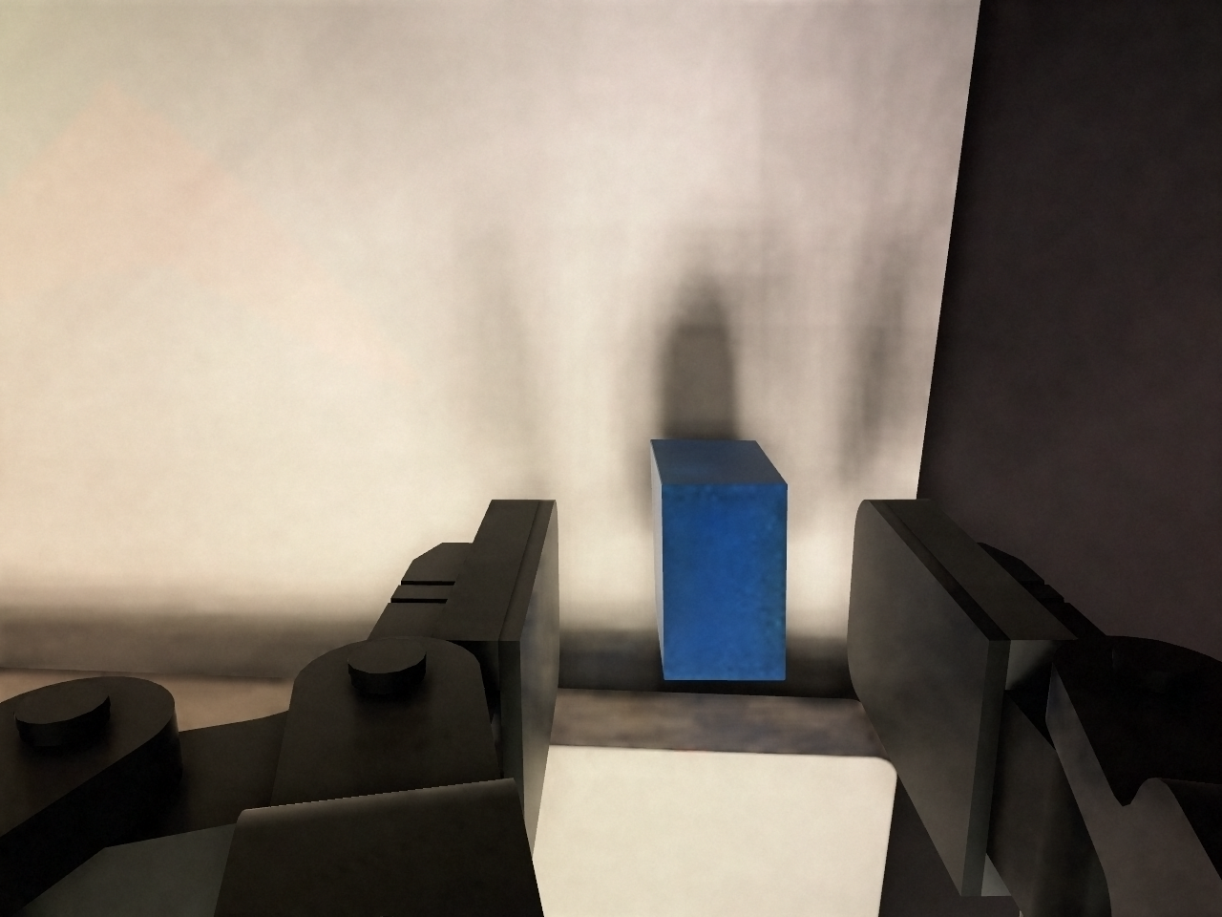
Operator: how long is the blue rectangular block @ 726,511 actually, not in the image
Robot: approximately 2.6 cm
